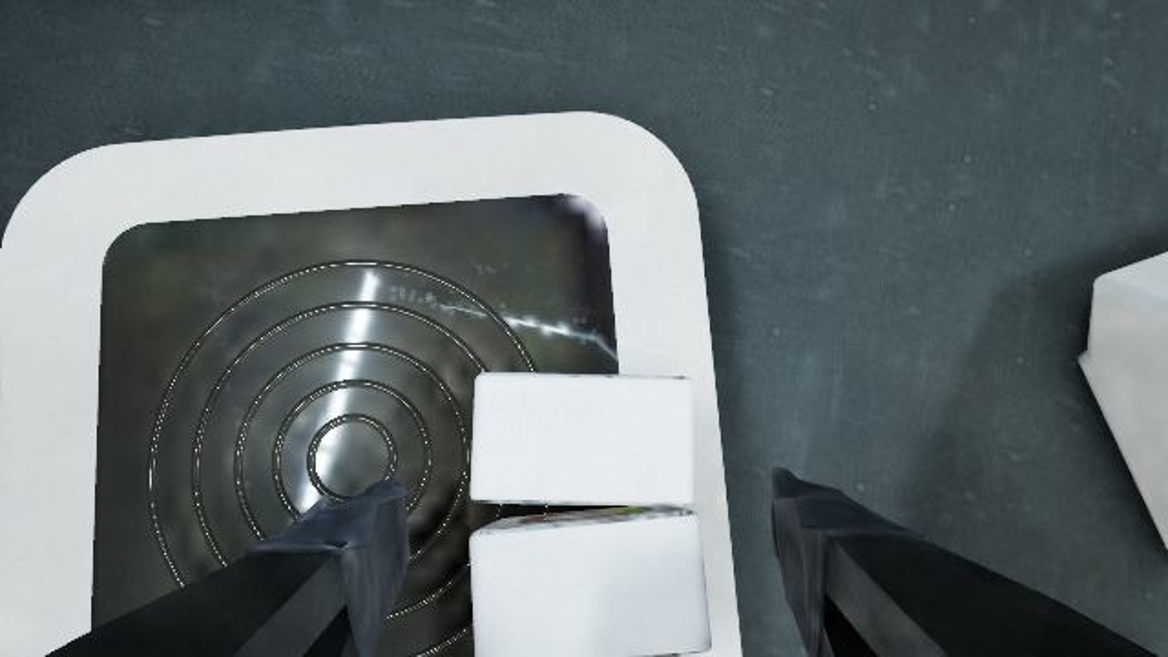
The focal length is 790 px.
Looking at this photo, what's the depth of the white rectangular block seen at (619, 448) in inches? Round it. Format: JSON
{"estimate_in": 5}
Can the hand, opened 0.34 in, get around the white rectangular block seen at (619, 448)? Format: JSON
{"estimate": false}
